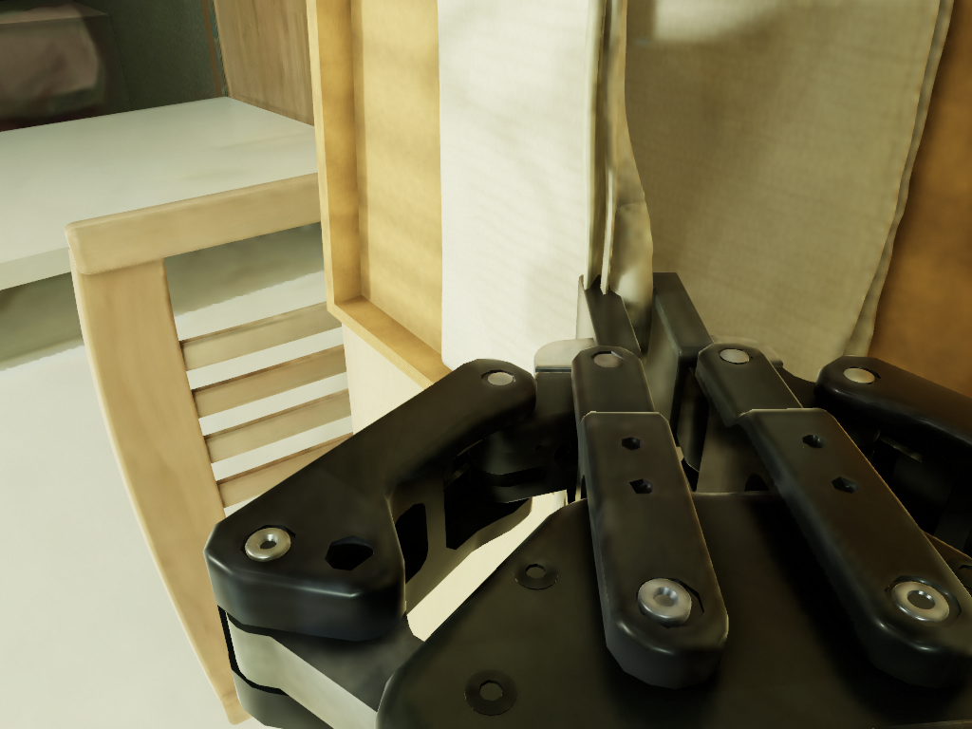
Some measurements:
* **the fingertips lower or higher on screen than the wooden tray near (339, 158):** Lower.
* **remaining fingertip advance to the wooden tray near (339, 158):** 21.0 cm.
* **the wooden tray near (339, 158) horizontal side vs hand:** Left.
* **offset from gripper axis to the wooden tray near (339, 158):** Left 10.1 cm / down 2.0 cm.
